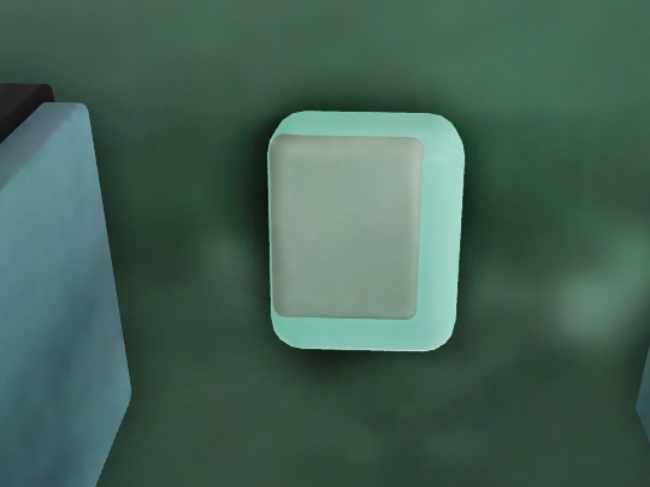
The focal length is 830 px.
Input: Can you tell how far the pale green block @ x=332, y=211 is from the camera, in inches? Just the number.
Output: 3.2
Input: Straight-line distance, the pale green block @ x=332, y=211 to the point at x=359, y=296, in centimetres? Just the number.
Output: 0.9
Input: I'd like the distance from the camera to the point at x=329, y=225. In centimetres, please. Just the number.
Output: 8.2
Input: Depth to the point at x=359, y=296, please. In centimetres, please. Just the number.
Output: 8.5
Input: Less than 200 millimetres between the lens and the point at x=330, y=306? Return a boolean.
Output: true
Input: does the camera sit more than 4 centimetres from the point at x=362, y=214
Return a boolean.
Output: true
